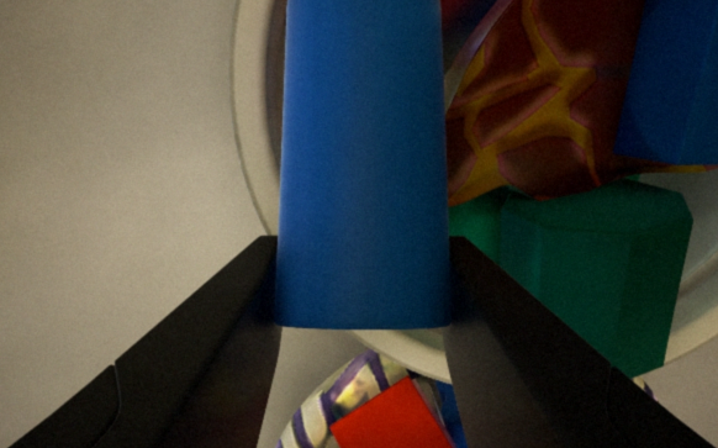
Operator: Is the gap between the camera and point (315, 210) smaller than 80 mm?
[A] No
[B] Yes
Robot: [B] Yes
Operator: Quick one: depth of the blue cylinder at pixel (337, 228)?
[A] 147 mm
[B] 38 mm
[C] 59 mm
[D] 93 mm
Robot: [C] 59 mm
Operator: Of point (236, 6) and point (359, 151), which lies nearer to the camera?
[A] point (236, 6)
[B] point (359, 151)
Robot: [B] point (359, 151)
